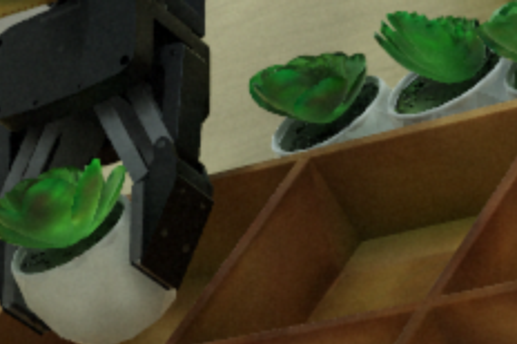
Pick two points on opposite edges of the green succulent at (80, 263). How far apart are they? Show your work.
Real size ≈ 7.8 cm
Opposite edges: (43, 172), (114, 343)
Size in pixels = sqrt((114 - 43)^2 + (343 - 172)^2) = 185 px
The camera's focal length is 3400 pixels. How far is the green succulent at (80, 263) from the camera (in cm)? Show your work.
Distance = focal length * real size / size in pixels = 3400 * 7.8 / 185 = 143.4 cm
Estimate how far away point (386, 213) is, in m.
1.411
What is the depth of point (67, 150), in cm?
143.5
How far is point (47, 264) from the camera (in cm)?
138.9
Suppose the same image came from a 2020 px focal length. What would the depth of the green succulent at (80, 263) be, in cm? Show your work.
Distance = focal length * real size / size in pixels = 2020 * 7.8 / 185 = 85.2 cm
